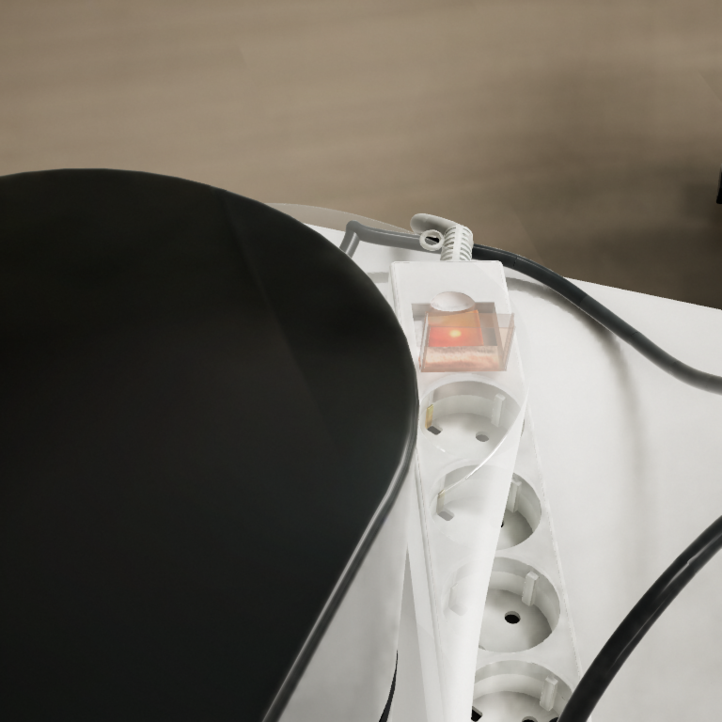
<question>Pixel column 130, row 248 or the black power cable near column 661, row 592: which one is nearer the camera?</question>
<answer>pixel column 130, row 248</answer>
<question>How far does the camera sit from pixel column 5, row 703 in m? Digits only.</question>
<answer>0.19</answer>
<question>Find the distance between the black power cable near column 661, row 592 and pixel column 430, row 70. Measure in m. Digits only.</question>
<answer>1.75</answer>
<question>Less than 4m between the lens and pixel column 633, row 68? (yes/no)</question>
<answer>yes</answer>
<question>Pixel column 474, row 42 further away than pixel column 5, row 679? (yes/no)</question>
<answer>yes</answer>
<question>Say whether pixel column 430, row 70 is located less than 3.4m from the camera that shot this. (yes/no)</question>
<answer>yes</answer>
